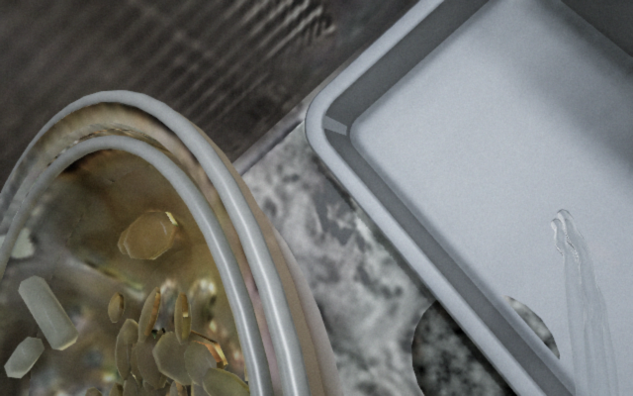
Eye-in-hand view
Give the depth of point x=449, y=256 relative to the camera. Give it in inches.
Around 11.1 in.
Give the depth of point x=572, y=156 relative to the camera. Give it in inches.
Around 10.9 in.
Give the depth of point x=354, y=164 relative to the camera. Give it in inches.
Around 11.5 in.
